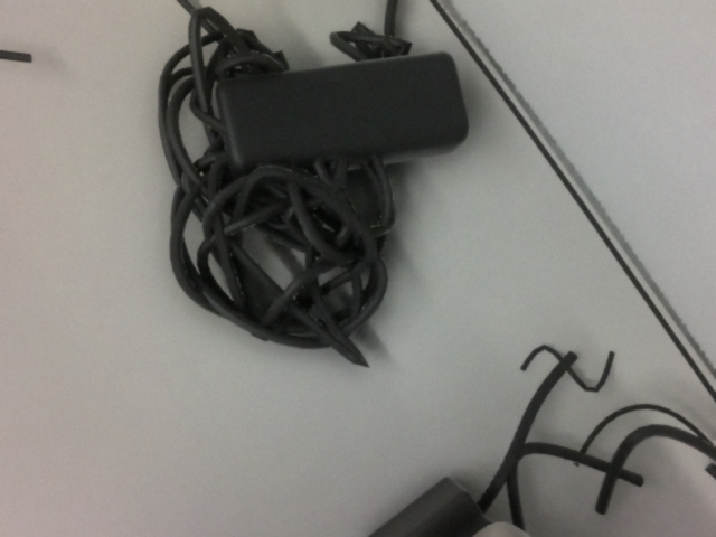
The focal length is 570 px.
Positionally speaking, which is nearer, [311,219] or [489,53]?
[311,219]

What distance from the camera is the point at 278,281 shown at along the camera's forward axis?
266 mm

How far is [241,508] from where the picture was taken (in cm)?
25.3

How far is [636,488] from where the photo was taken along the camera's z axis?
281 millimetres

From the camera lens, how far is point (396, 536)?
0.240 meters

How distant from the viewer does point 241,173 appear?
242 millimetres

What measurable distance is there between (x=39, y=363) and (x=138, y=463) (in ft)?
0.201

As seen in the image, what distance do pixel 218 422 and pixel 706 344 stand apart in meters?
0.242

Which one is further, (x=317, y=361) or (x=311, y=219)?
(x=317, y=361)

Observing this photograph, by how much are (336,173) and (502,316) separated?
4.31 inches

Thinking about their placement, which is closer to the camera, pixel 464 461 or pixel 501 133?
pixel 464 461

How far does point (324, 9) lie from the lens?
285mm

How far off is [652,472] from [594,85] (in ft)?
0.626

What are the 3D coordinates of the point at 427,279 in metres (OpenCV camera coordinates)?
(0.034, 0.005, 0.277)

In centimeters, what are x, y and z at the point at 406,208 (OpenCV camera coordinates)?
(2.4, -3.0, 28.0)

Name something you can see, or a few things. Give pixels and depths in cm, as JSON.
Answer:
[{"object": "power brick", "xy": [356, 97], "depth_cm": 24.8}]

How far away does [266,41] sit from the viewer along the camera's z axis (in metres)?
0.278

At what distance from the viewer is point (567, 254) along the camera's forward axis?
290 mm
